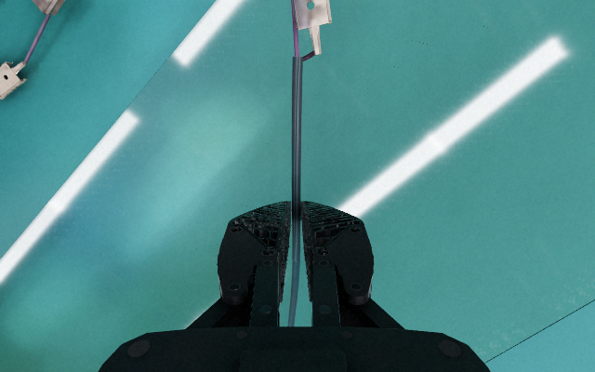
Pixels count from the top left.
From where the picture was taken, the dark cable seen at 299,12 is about 6 inches away.
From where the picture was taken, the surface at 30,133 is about 11 inches away.
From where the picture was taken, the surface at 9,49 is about 10 inches away.
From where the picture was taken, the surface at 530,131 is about 11 inches away.
